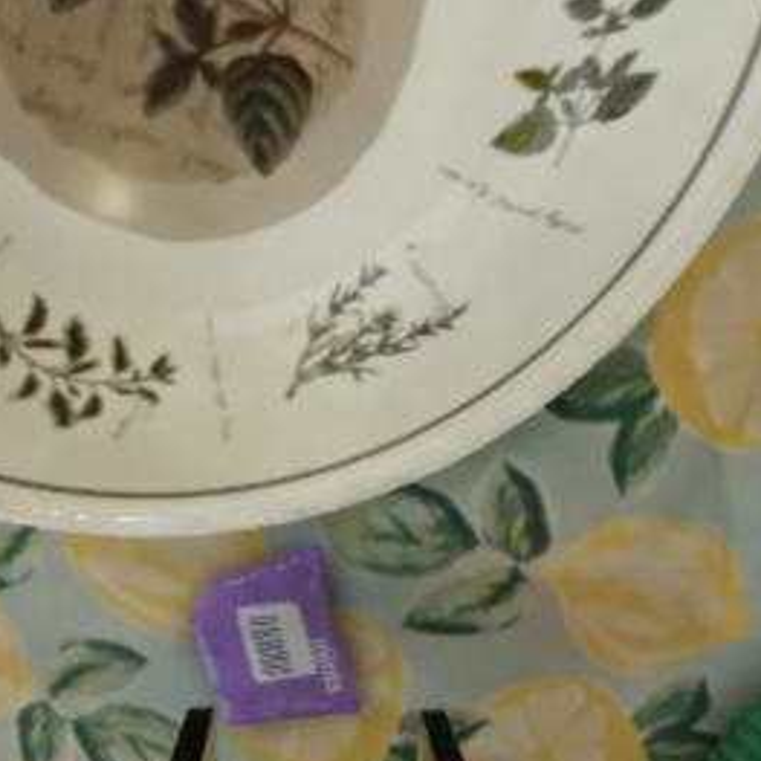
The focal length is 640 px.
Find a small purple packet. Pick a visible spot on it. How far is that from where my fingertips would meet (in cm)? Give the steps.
Where the fingertips would meet: at (315, 733), depth ≈ 17.5 cm
Small purple packet: at (276, 629), depth ≈ 23.8 cm
Forward = object depth − fingertip depth = 23.8 − 17.5 = 6.3 cm
Right of the fingertips ≈ -1.4 cm
Down from the fingertips ≈ -1.1 cm
Distance = √(forward² + right² + down²) = √(6.3² + (-1.4)² + (-1.1)²) = 6.5 cm
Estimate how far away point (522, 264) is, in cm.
18.4
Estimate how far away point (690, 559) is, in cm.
24.6
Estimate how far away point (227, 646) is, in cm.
24.0
